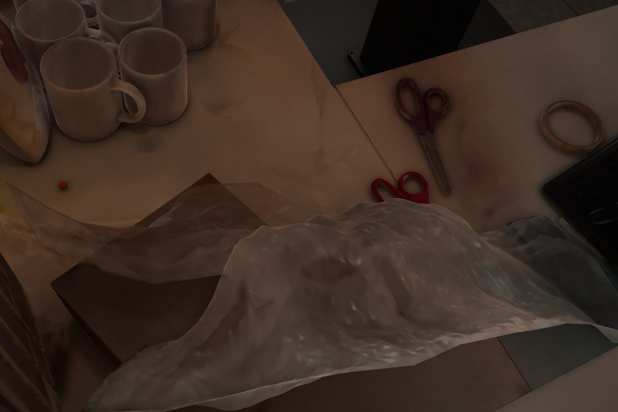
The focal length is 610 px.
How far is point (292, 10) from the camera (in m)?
1.436
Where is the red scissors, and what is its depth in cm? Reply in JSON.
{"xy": [421, 197], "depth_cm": 75.8}
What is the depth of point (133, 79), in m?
0.714
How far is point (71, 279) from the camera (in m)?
0.555
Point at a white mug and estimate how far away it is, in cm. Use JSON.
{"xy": [76, 92], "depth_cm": 67.9}
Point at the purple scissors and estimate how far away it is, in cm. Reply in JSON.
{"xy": [425, 120], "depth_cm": 82.3}
